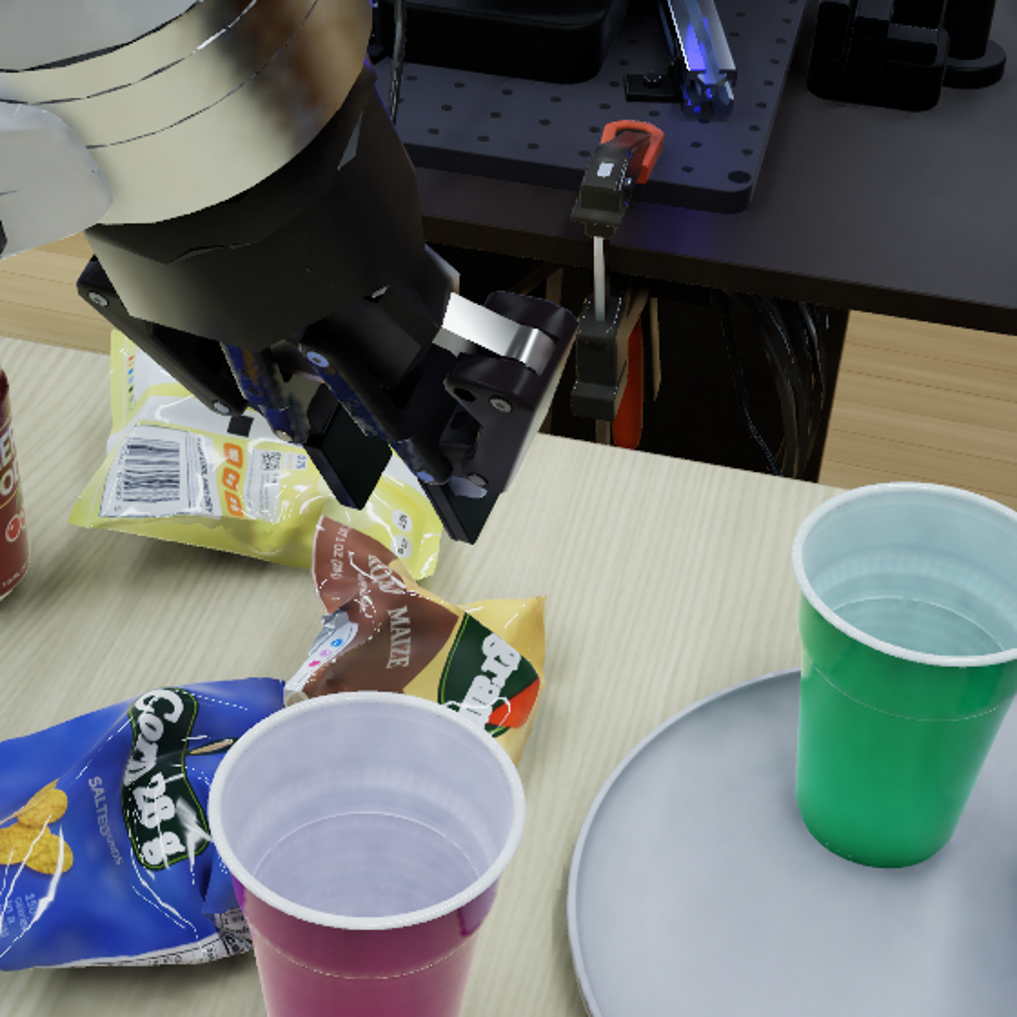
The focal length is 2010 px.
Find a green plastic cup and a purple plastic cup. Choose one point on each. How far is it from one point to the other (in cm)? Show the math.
Green plastic cup: pixel (879, 718), depth ≈ 66.2 cm
Purple plastic cup: pixel (378, 830), depth ≈ 64.5 cm
Gap across the image ≈ 16.8 cm
Depth gap = 66.2 - 64.5 = 1.7 cm
Straight-line distance = sqrt(gap across the image^2 + depth gap^2) = sqrt(16.8^2 + 1.7^2) = 16.9 cm
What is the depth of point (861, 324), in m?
2.309
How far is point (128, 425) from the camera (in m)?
0.842
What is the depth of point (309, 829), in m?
0.638
